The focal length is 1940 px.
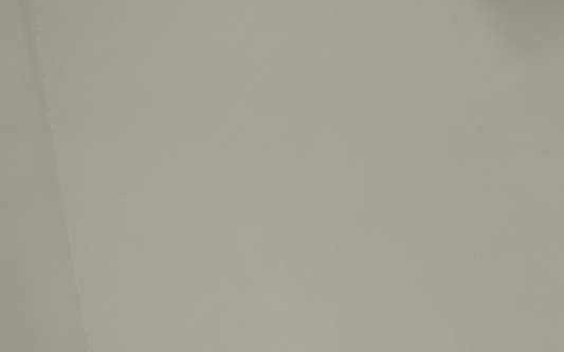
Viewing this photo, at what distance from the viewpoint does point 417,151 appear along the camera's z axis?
0.60 m

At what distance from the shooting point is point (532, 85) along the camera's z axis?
58.6cm

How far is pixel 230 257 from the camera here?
63.2 centimetres

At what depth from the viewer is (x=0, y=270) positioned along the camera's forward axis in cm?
69.2

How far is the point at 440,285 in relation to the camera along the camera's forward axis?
0.58 meters

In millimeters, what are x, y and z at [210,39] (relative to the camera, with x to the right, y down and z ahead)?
(-25, -47, 671)

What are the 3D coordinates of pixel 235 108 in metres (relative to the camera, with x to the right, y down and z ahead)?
(-0.016, -0.023, 0.653)

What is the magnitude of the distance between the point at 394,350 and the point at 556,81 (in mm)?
95

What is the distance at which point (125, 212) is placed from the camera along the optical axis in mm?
666

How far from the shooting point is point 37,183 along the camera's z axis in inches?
27.41

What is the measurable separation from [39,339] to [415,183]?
153 mm

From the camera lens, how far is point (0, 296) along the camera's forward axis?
2.256ft

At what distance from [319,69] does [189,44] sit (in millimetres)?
59

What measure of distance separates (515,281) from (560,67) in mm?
68

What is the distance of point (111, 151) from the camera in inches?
26.78

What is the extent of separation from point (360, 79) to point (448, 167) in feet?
0.16

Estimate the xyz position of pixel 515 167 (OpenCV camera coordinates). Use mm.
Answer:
(70, -3, 579)
